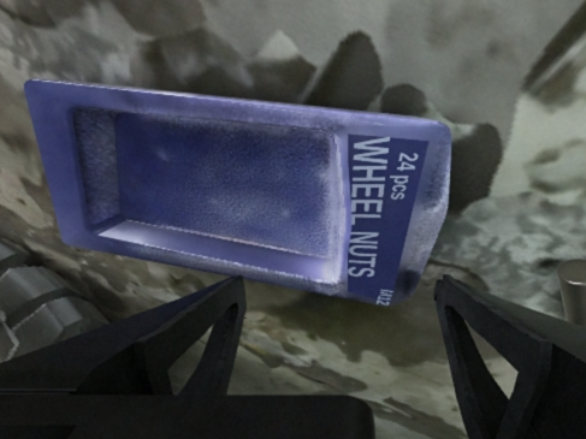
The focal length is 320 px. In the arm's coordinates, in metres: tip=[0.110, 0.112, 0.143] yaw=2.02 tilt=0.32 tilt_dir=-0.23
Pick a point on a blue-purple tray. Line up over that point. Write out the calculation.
Blue-purple tray: pixel (366, 233)
Spot straight below the gripper: (360, 211)
Gap right in the image ~ 0.005 m
Gap up in the image ~ -0.016 m
Image right, in the arm's axes = (cos(yaw), sin(yaw)) = (cos(2.02), sin(2.02)) = (-0.434, 0.901)
Image up, in the arm's axes = (-sin(yaw), cos(yaw)) = (-0.901, -0.434)
Move = gap right * image right + gap up * image up = 0.005 * (-0.434, 0.901) + (-0.016) * (-0.901, -0.434) = (0.012, 0.011) m
New position = tip + move = (0.110, 0.112) + (0.012, 0.011) = (0.122, 0.123) m
Length of the move = sqrt(0.012**2 + 0.011**2) = 0.016 m
Lined up before the move (within 0.02 m)? 0.016 < 0.02, so yes
